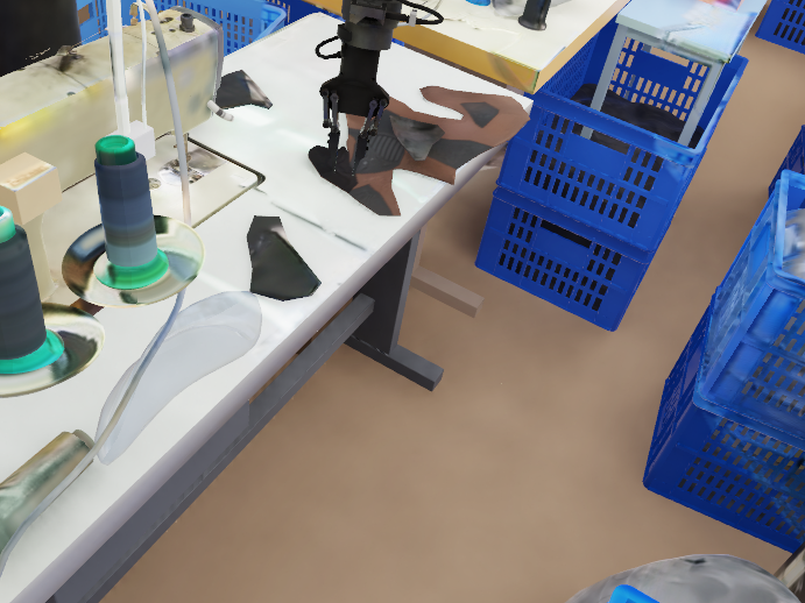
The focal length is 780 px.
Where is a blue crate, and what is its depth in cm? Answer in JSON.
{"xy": [746, 341], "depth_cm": 142.6}
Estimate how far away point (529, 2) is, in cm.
157.8
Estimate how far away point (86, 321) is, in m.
0.606
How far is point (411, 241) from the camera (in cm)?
163.9
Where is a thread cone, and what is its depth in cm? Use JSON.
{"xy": [126, 233], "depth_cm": 61.7}
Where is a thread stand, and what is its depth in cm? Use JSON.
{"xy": [76, 327], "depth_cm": 60.5}
